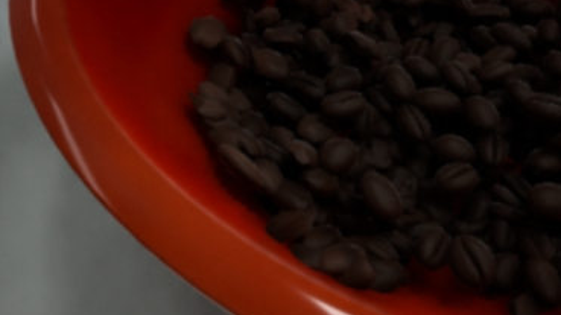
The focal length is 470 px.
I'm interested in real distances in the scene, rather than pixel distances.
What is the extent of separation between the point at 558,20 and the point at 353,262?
0.320ft

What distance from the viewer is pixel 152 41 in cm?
9.9

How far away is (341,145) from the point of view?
9.9cm

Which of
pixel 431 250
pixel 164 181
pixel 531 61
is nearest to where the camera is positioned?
pixel 164 181

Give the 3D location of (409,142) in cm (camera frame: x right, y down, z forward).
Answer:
(3.2, -0.4, 11.5)

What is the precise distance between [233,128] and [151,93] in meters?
0.018

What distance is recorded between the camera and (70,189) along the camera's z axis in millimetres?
117

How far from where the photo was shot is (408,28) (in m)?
0.144

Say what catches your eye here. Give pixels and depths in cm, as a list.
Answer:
- coffee bean (511, 38): 12.3 cm

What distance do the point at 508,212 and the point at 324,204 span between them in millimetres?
40

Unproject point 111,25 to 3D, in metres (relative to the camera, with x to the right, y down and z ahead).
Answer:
(-0.030, -0.023, 0.086)

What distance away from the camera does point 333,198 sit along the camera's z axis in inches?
3.97

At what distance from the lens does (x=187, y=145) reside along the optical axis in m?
0.092

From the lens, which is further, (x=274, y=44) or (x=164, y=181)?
(x=274, y=44)

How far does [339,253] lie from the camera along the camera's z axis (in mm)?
89

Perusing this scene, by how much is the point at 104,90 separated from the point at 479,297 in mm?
81

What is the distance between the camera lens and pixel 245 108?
0.358 ft

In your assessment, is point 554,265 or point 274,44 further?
point 274,44
